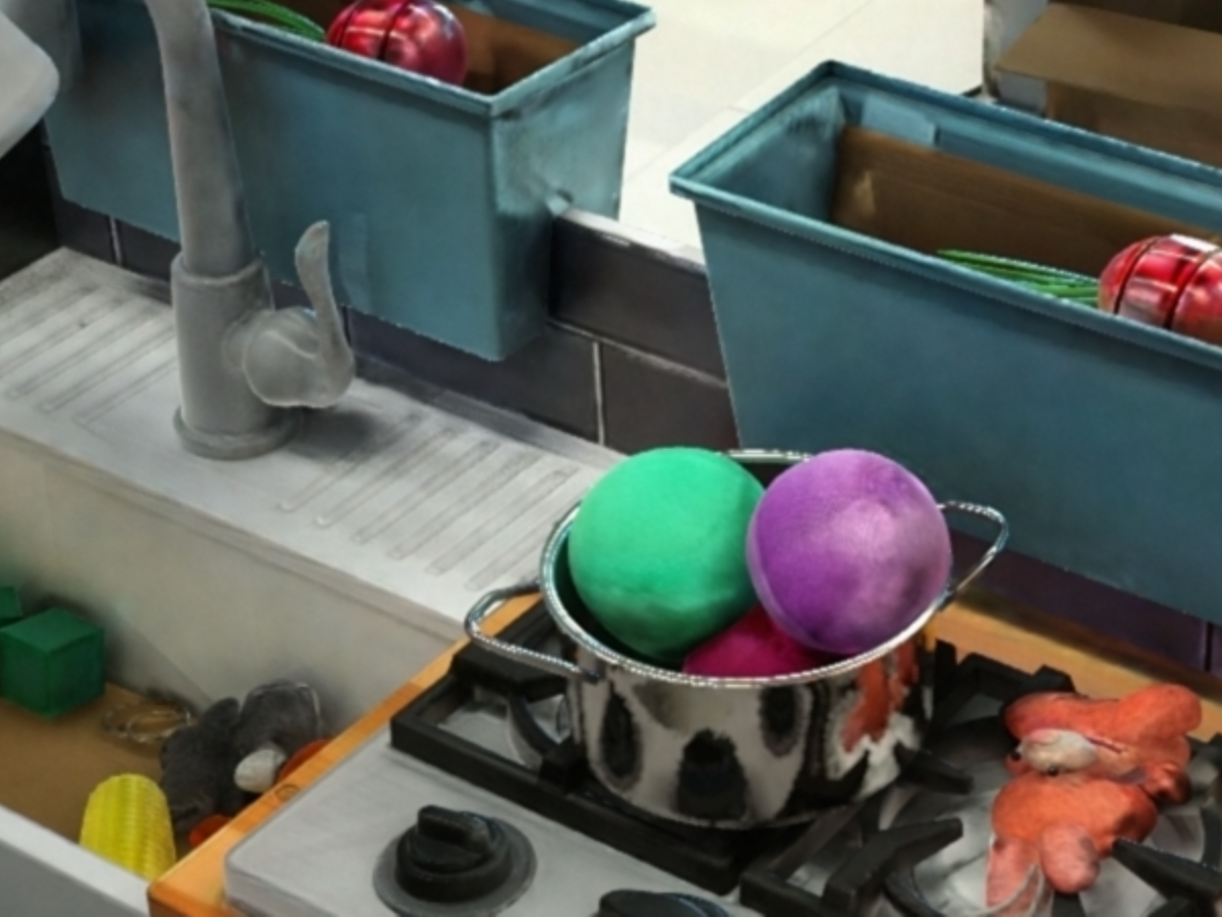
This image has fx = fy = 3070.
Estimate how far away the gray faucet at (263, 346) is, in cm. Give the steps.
Physical span: about 8.1 cm
Endpoints: (262, 248), (265, 454)
Span in the image = sqrt((265 - 262)^2 + (454 - 248)^2) = 206 px
Depth = focal length * physical span / span in the image = 3070 * 8.1 / 206 = 120.7 cm
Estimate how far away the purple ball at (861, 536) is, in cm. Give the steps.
Physical span: about 6.1 cm
Endpoints: (765, 609), (925, 489)
Span in the image = sqrt((925 - 765)^2 + (609 - 489)^2) = 200 px
Depth = focal length * physical span / span in the image = 3070 * 6.1 / 200 = 93.6 cm
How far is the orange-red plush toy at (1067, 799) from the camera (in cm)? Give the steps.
Physical span: about 5.0 cm
Endpoints: (1002, 786), (1158, 818)
Span in the image = sqrt((1158 - 1002)^2 + (818 - 786)^2) = 159 px
Depth = focal length * physical span / span in the image = 3070 * 5.0 / 159 = 96.5 cm
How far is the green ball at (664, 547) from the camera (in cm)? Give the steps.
Physical span: about 6.6 cm
Endpoints: (658, 657), (670, 448)
Span in the image = sqrt((670 - 658)^2 + (657 - 448)^2) = 209 px
Depth = focal length * physical span / span in the image = 3070 * 6.6 / 209 = 96.9 cm
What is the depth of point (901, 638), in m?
0.929
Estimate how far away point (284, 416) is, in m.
1.198
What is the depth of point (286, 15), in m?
1.180
